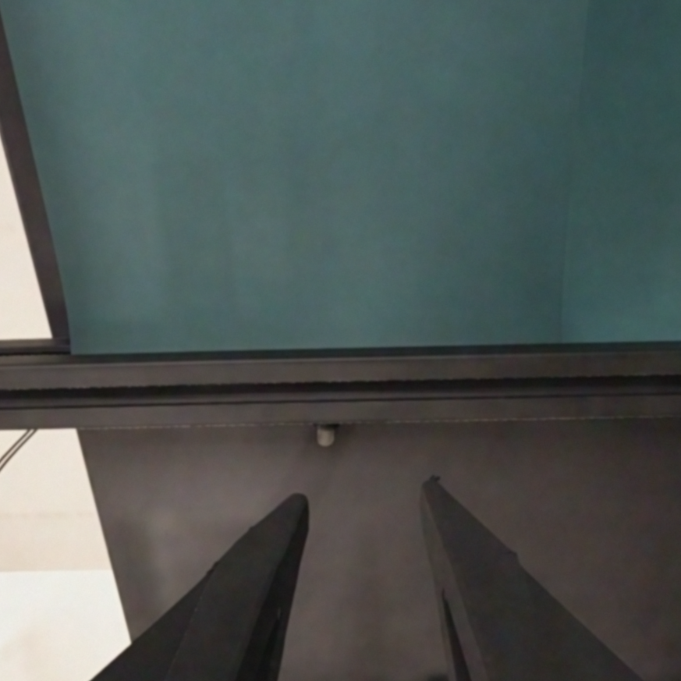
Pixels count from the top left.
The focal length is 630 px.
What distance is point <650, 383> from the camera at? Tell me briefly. It's about 17.1 centimetres away.
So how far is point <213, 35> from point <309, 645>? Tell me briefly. 20.4 centimetres or so.
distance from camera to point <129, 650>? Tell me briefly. Estimated at 9.1 centimetres.
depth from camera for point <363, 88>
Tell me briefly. Maybe 15.5 centimetres.
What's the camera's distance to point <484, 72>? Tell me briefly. Depth: 15.2 centimetres.
